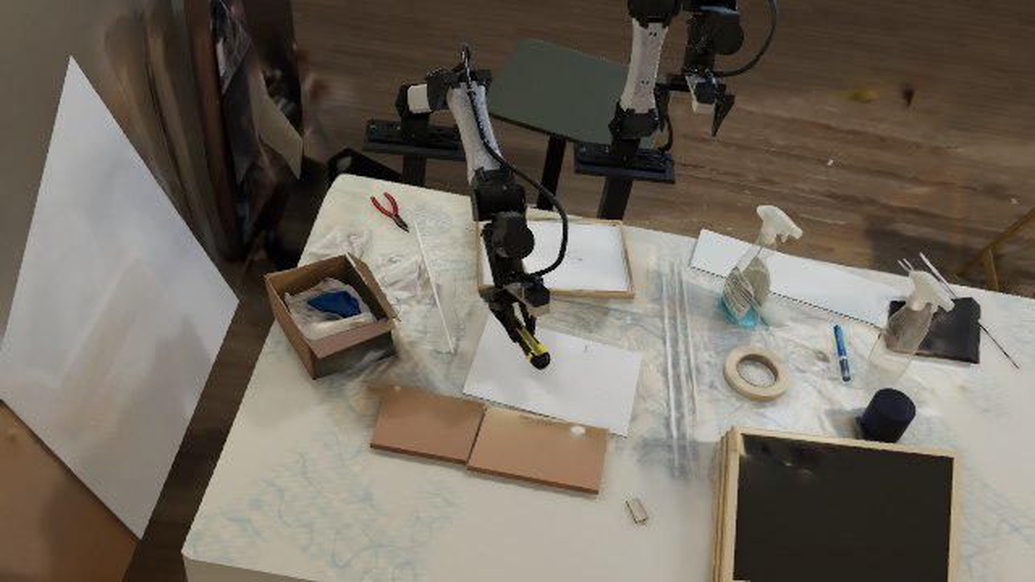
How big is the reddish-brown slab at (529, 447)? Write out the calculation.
Real size: about 21.3 cm
Opposite edges: (477, 438), (604, 462)
Size in pixels = sqrt((604 - 477)^2 + (462 - 438)^2) = 129 px
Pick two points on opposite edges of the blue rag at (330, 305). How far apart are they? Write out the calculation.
Real size: about 7.8 cm
Opposite edges: (313, 308), (358, 302)
Size in pixels = sqrt((358 - 313)^2 + (308 - 302)^2) = 45 px
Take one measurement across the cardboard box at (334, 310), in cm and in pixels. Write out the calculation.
Real size: about 20.2 cm
Opposite edges: (319, 260), (352, 368)
Size in pixels = sqrt((352 - 319)^2 + (368 - 260)^2) = 113 px
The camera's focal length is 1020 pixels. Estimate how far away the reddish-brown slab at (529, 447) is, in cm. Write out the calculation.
Distance = focal length * real size / size in pixels = 1020 * 21.3 / 129 = 168.4 cm
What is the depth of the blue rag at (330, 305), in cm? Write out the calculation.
Distance = focal length * real size / size in pixels = 1020 * 7.8 / 45 = 176.8 cm
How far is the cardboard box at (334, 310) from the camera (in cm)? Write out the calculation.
Distance = focal length * real size / size in pixels = 1020 * 20.2 / 113 = 182.3 cm
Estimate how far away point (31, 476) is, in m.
1.929
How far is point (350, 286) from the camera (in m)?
1.835
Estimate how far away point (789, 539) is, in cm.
159.0
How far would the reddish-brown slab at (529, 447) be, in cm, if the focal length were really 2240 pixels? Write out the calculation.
Distance = focal length * real size / size in pixels = 2240 * 21.3 / 129 = 369.9 cm
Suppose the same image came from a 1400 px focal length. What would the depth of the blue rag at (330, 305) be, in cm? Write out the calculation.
Distance = focal length * real size / size in pixels = 1400 * 7.8 / 45 = 242.7 cm
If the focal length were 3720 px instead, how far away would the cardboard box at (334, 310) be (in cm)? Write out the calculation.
Distance = focal length * real size / size in pixels = 3720 * 20.2 / 113 = 665.0 cm
